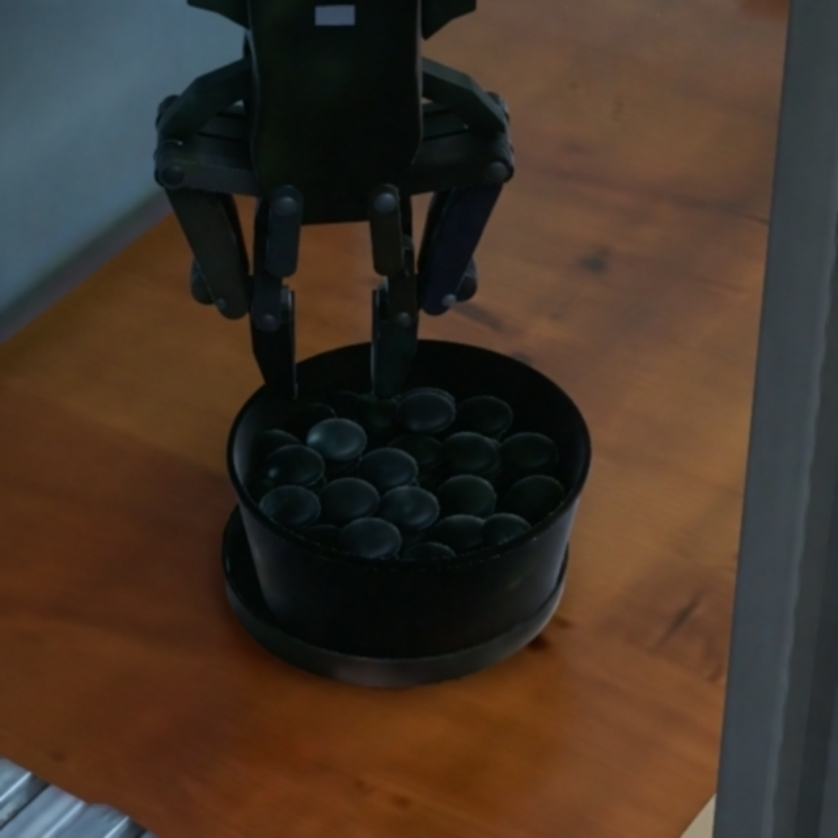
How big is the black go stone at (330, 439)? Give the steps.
True size ≈ 2.1 cm
Edges: (306, 439), (366, 439)
Apparent size = 366 - 306 = 60 px
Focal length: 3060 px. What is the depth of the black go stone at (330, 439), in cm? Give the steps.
Distance from the camera = focal length · true size / apparent size = 3060 · 2.1 / 60 = 107.1 cm
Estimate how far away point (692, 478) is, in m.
1.144
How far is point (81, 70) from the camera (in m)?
1.190
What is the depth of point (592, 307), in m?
1.231
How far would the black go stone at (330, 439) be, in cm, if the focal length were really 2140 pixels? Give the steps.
Distance from the camera = focal length · true size / apparent size = 2140 · 2.1 / 60 = 74.9 cm
